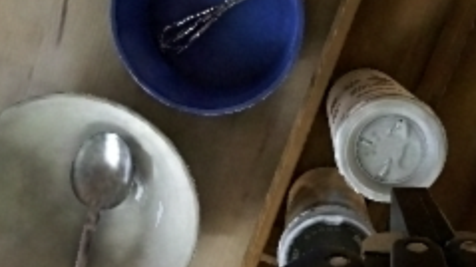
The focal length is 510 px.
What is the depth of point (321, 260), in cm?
11.0
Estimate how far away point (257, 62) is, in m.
0.332
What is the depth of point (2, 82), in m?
0.338
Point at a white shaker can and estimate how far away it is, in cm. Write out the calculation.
Position in the image: (381, 126)
Edges: (332, 142), (440, 121)
Apparent span = √((440 - 332)² + (142 - 121)²) = 110 px
Real span ≈ 4.7 cm
Distance from the camera = focal length × real span / apparent span = 510 × 4.7 / 110 = 21.8 cm
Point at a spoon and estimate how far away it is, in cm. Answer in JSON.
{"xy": [104, 172], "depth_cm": 33.5}
